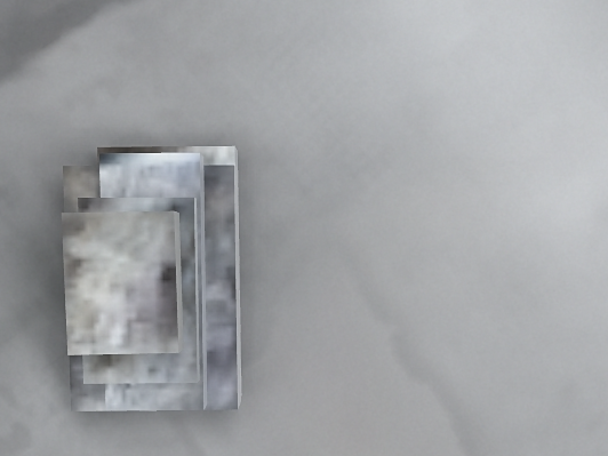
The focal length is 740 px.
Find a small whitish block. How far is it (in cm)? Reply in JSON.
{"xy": [142, 310], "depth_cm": 20.0}
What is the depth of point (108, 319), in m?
0.200
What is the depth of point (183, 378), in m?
0.210
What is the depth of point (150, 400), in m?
0.216
